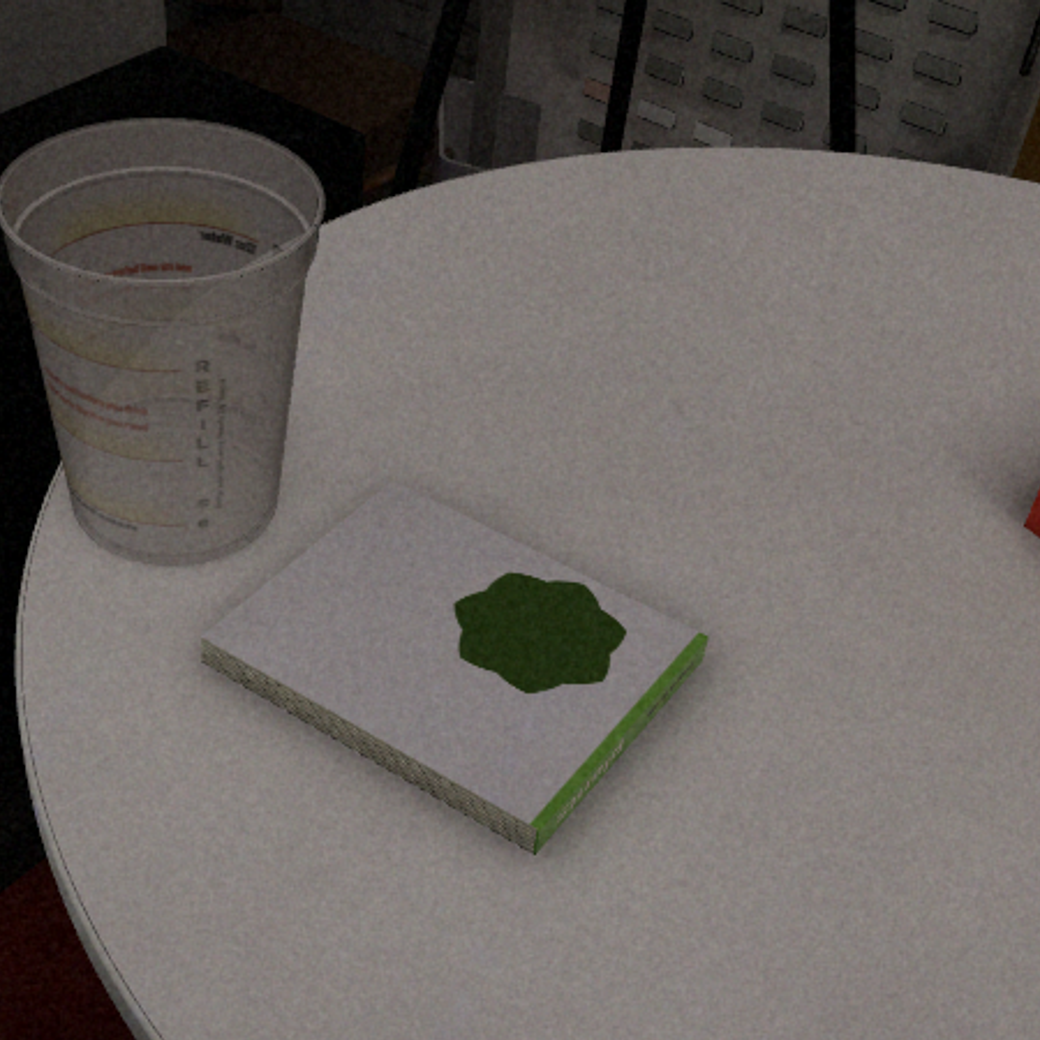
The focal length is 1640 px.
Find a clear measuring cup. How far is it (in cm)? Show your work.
Position in the image: (190, 269)
Endpoints: (137, 117), (249, 544)
Size in pixels = sqrt((249 - 137)^2 + (544 - 117)^2) = 441 px
True size: about 13.4 cm
Depth = focal length * true size / size in pixels = 1640 * 13.4 / 441 = 49.8 cm
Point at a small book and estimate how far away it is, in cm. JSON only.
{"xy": [472, 659], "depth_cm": 48.2}
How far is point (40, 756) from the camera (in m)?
0.458
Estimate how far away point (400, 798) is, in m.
0.456
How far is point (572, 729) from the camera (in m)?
0.464
